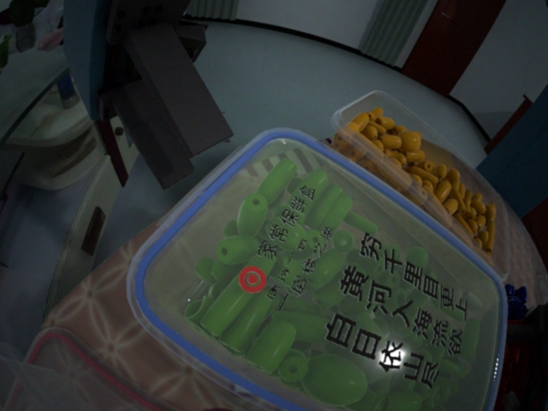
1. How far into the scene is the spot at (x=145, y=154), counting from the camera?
Depth: 4.9 inches.
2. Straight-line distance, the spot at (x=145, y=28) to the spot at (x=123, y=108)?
Around 2.3 inches, point to point.
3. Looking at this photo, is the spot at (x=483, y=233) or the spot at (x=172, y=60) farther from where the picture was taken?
The more distant is the spot at (x=483, y=233).
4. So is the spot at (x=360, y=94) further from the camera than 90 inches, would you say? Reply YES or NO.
NO.
